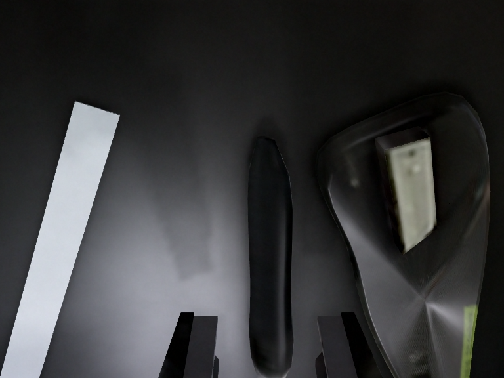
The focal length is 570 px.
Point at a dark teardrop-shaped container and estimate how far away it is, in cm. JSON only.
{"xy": [403, 177], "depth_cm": 17.4}
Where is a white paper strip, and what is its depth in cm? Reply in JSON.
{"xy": [50, 285], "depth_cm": 19.3}
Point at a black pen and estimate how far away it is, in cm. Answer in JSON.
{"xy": [272, 201], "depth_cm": 17.9}
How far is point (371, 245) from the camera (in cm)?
19.4
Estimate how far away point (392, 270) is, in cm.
20.0
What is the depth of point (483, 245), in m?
0.199
